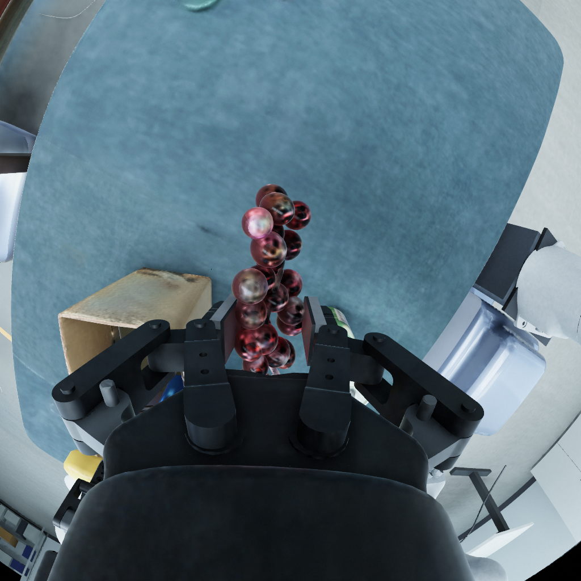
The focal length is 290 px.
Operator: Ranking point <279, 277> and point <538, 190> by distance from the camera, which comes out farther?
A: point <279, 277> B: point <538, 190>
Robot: B
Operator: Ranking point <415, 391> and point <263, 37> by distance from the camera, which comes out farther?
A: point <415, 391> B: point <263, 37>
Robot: B
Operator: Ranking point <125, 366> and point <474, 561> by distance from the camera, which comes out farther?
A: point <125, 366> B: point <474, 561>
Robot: B
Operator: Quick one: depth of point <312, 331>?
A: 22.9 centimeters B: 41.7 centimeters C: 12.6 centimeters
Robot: C
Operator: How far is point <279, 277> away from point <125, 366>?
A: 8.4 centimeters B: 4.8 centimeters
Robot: A
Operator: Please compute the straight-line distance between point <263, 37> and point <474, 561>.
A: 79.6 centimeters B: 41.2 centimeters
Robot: A
